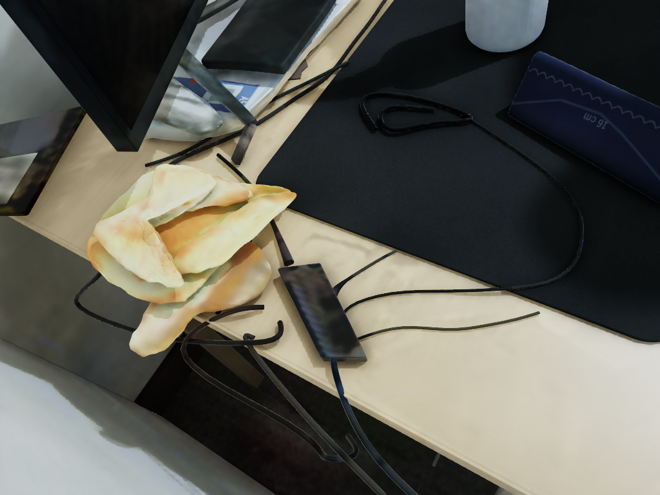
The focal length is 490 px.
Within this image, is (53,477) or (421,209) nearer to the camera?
(53,477)

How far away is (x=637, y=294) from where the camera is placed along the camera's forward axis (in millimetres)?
376

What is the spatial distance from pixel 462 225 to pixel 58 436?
40.0 centimetres

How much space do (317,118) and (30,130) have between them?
1.339 ft

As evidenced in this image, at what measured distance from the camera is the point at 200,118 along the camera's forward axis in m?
0.559

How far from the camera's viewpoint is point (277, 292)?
452mm

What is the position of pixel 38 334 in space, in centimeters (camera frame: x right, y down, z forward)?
(-51.9, 15.6, 87.1)

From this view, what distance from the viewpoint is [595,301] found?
0.380m

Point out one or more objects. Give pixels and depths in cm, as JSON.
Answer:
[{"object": "monitor", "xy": [87, 38], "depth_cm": 36.6}, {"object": "black hub", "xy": [343, 338], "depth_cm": 40.0}, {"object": "yellow orange cloth", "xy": [207, 259], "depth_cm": 43.5}, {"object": "dark blue case", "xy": [550, 88], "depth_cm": 45.4}, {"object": "black cables", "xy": [200, 341], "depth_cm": 46.5}]

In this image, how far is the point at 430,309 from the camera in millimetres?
411

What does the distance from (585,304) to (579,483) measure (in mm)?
130

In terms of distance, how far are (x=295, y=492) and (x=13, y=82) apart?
0.928m

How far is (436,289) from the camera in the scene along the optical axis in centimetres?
41.9

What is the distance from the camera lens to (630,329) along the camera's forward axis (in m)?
0.364

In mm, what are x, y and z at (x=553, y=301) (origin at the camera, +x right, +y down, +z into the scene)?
(177, 43, 388)

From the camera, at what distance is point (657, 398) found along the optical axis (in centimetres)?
34.0

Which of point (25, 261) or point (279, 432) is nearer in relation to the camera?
point (25, 261)

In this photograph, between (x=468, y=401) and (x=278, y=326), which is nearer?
(x=468, y=401)
